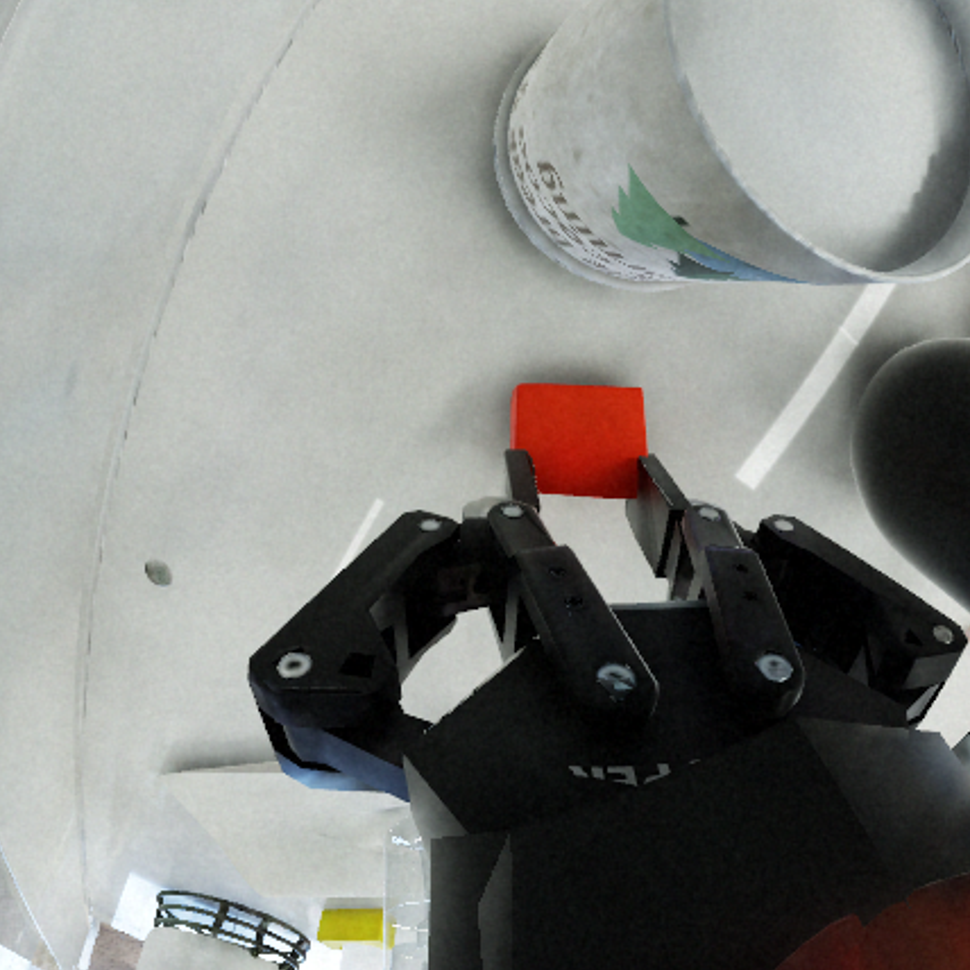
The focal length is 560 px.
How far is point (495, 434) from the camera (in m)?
0.20
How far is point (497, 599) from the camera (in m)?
0.13
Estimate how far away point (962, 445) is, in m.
0.12
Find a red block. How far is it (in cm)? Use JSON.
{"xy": [551, 418], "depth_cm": 16.8}
